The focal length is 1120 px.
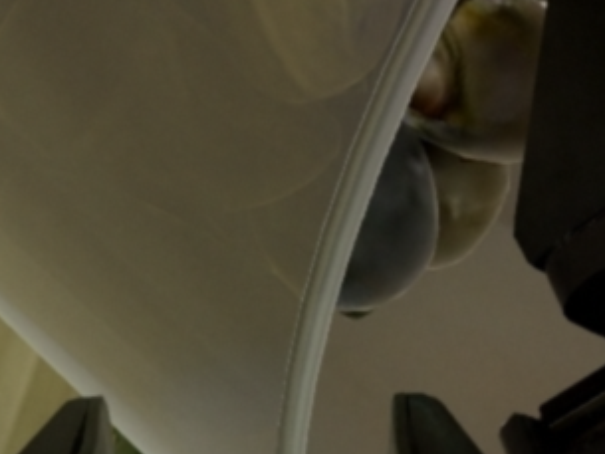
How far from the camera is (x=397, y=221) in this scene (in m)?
0.19

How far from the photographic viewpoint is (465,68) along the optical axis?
18.7cm

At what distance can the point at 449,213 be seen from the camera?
0.22m

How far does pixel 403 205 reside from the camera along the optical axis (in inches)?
7.50

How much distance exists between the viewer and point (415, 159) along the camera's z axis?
0.633ft

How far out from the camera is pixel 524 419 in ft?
0.38

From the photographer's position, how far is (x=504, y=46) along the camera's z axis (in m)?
0.19

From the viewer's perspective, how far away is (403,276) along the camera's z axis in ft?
0.65

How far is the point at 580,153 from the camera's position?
120mm
